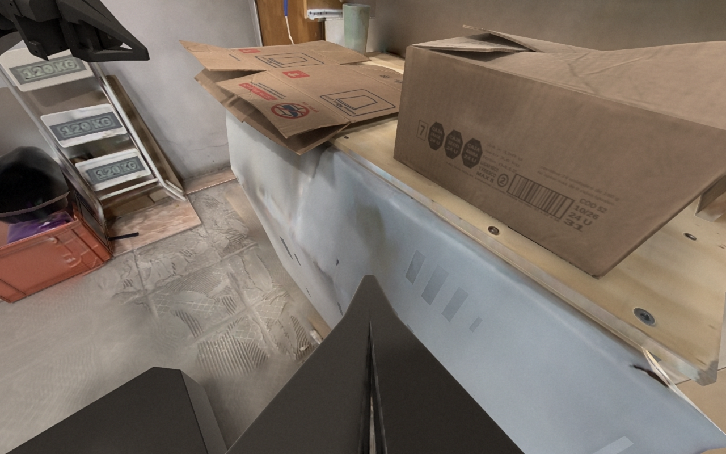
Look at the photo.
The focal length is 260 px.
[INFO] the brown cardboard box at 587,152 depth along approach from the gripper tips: 163 mm.
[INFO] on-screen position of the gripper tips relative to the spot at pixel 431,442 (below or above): Above.
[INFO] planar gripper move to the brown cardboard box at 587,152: Right 203 mm, up 10 mm.
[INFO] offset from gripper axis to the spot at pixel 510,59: Right 159 mm, up 84 mm.
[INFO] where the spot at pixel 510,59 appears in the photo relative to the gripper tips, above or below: Above.
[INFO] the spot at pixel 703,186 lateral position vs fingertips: Right 255 mm.
